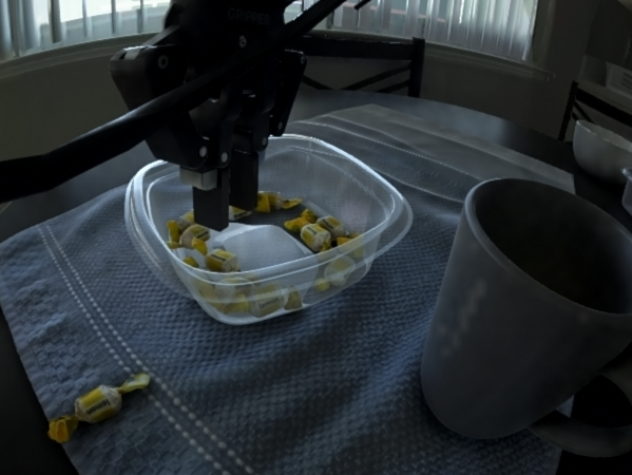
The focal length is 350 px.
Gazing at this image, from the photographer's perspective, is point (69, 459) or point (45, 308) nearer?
point (69, 459)

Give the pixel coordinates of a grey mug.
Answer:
(561, 304)

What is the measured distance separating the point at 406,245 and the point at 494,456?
0.17 m

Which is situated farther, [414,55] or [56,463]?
[414,55]

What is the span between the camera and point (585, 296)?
0.13 m

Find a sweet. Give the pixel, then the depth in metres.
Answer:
(98, 399), 0.132 metres

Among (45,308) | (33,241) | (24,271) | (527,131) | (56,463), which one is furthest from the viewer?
(527,131)

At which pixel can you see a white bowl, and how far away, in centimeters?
[601, 153], 42.3 centimeters

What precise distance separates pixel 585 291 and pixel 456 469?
105 mm

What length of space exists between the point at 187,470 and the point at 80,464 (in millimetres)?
53

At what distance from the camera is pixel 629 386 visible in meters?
0.07

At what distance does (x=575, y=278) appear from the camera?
140 millimetres

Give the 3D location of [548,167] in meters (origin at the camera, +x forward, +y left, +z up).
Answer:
(0.469, -0.379, 0.110)

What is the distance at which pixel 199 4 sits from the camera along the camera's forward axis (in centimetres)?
11.5

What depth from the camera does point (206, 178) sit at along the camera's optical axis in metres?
0.16

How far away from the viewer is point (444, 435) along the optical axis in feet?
0.47

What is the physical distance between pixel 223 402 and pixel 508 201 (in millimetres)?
165

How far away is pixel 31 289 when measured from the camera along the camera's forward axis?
18.7cm

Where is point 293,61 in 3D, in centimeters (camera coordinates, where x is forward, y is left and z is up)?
(19.7, 1.4, 10.9)

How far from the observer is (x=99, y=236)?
24.4 centimetres
